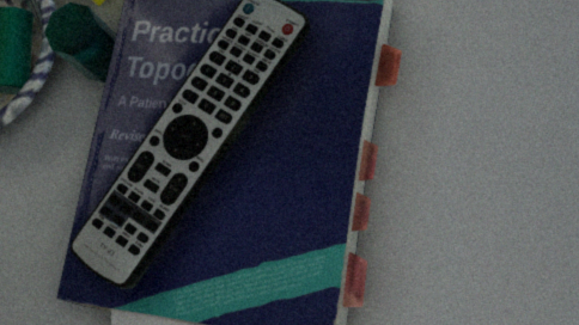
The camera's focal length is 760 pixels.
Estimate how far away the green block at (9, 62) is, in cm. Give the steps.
Actual size ~ 6.5 cm
Opposite edges: (8, 94), (13, 7)
Size in the image = sqrt((13 - 8)**2 + (94 - 7)**2) = 87 px
Depth = focal length * actual size / size in the image = 760 * 6.5 / 87 = 56.8 cm
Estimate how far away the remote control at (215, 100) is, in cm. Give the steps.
Actual size ~ 20.6 cm
Opposite edges: (95, 274), (285, 2)
Size in the image = sqrt((285 - 95)**2 + (274 - 2)**2) = 332 px
Depth = focal length * actual size / size in the image = 760 * 20.6 / 332 = 47.2 cm
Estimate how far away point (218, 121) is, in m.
0.468
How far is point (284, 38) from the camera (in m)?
0.470
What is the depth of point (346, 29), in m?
0.481
